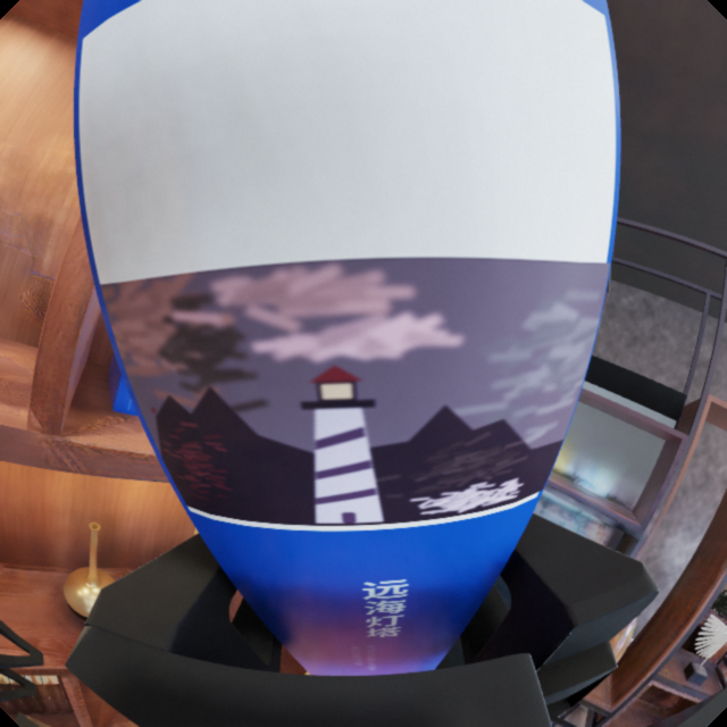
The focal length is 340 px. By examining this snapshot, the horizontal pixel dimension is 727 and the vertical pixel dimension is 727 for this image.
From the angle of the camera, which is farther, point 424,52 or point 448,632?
point 448,632

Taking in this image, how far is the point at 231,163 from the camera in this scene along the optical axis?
0.065 feet

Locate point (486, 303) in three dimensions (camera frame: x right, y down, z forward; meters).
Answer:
(0.010, -0.005, 0.026)

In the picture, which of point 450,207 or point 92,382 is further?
point 92,382

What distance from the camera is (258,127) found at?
19 millimetres

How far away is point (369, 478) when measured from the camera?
1.33 inches

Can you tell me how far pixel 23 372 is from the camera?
33.5 centimetres

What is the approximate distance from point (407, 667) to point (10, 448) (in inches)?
17.49

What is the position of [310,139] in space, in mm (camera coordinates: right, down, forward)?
(-4, -15, 19)

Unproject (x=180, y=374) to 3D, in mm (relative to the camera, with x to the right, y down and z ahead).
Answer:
(-17, 1, 28)

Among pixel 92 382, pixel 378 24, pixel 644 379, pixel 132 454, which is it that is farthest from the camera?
pixel 644 379

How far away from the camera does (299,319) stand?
26mm

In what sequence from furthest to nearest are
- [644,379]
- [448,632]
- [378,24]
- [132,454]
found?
[644,379], [132,454], [448,632], [378,24]

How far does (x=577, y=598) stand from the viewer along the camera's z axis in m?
0.035

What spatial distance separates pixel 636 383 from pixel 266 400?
1494 mm

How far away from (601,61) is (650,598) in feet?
0.231

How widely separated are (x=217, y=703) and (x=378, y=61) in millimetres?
68

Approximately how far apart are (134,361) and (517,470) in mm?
43

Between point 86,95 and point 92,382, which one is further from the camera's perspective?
point 92,382

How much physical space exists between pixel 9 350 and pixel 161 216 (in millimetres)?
656

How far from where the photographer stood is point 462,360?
0.091 ft

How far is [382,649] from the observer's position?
6.7 centimetres

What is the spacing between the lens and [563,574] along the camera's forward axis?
41mm
